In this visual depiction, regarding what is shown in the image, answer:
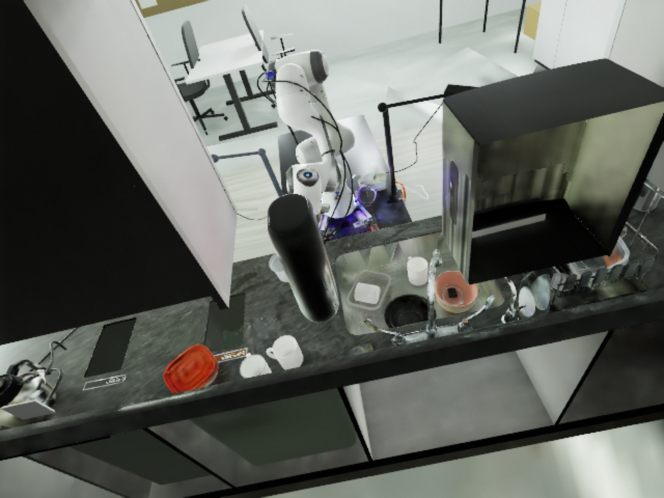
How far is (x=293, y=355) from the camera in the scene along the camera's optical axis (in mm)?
1136

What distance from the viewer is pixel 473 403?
5.694 feet

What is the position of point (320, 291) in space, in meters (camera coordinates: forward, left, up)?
(0.822, 0.026, -0.091)

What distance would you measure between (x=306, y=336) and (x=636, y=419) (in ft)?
5.037

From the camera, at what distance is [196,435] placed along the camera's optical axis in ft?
4.775

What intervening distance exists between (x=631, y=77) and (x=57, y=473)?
2526 millimetres

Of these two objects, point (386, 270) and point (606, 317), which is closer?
point (606, 317)

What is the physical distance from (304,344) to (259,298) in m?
0.288

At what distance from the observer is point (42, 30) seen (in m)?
0.437

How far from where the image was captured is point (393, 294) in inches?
59.18

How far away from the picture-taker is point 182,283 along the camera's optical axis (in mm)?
748

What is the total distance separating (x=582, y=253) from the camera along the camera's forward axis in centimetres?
88.3

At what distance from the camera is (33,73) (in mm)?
465

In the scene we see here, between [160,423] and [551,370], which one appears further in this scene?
[551,370]

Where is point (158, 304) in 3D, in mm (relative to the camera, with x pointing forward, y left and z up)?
(781, 358, -114)

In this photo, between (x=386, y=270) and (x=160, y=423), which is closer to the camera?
(x=160, y=423)

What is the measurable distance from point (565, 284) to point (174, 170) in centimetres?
104.0
